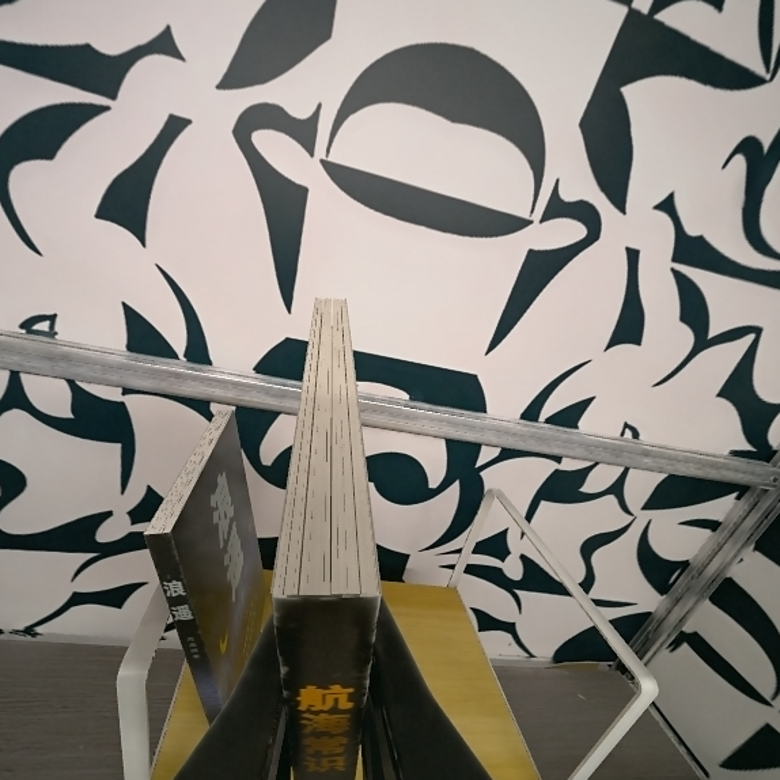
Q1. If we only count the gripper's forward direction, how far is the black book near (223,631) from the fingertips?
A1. Approx. 8.7 cm.

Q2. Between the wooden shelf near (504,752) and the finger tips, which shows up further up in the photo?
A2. The finger tips.

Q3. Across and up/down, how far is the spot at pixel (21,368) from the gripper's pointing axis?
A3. Left: 29.8 cm / down: 2.6 cm.

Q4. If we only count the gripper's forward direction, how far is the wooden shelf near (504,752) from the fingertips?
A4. Approx. 7.7 cm.

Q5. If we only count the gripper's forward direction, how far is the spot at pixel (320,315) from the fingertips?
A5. Approx. 8.3 cm.

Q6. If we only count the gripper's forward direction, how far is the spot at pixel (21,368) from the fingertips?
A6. Approx. 27.8 cm.

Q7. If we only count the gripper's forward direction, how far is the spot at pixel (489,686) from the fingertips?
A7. Approx. 12.7 cm.

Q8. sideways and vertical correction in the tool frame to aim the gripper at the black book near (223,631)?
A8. Left: 7.2 cm / down: 14.1 cm.

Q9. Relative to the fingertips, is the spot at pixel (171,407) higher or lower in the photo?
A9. Higher.

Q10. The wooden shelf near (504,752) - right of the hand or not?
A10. Yes

